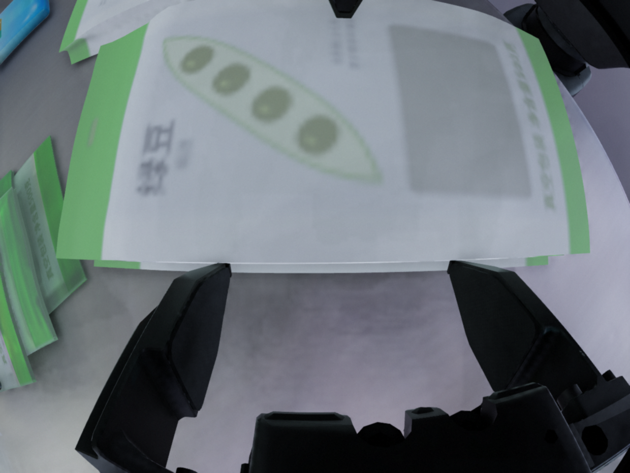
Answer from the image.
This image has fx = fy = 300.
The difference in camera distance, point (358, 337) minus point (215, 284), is 7.5 centimeters.
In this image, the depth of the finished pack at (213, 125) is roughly 10.5 centimeters.
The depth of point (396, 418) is 15.8 centimeters.
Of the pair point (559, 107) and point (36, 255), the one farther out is point (36, 255).
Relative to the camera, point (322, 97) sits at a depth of 10.6 centimeters.
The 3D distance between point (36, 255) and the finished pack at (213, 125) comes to 19.8 centimeters.
